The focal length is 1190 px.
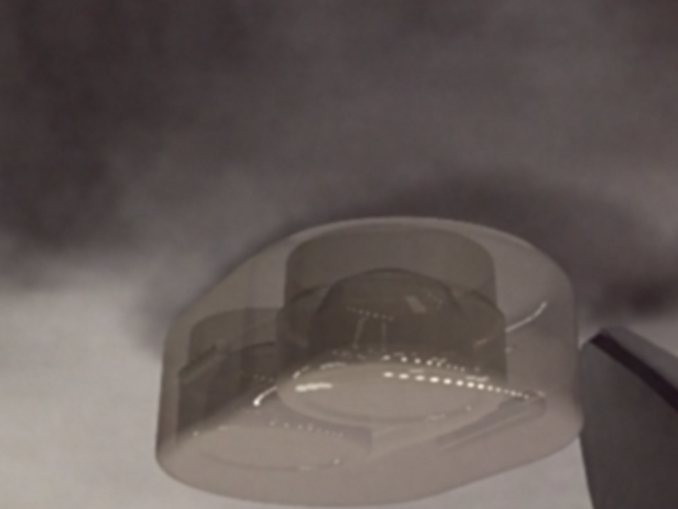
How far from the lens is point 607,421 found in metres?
0.138

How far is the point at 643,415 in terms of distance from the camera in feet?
0.405

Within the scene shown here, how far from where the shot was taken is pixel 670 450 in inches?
4.57

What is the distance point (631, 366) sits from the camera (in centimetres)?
12.8

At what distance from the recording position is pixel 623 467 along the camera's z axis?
133 mm

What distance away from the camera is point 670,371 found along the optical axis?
0.126 metres

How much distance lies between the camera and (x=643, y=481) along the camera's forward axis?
4.94 inches

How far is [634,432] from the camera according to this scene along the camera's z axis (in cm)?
12.7

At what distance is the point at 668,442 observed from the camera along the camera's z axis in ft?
0.382
